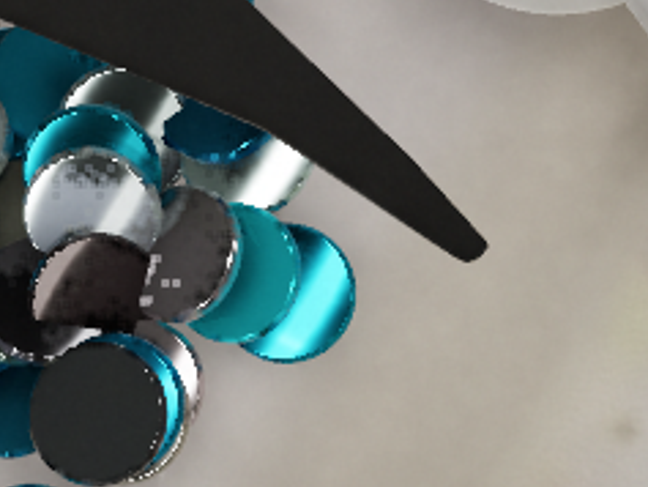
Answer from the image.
the surface at [261, 340] depth	24 cm
depth reading for the surface at [118, 337]	24 cm
measured depth of the surface at [94, 168]	24 cm
the surface at [47, 34] depth estimate	11 cm
the surface at [105, 370] or the surface at [269, 56] in front	the surface at [269, 56]
range to the surface at [23, 217]	24 cm
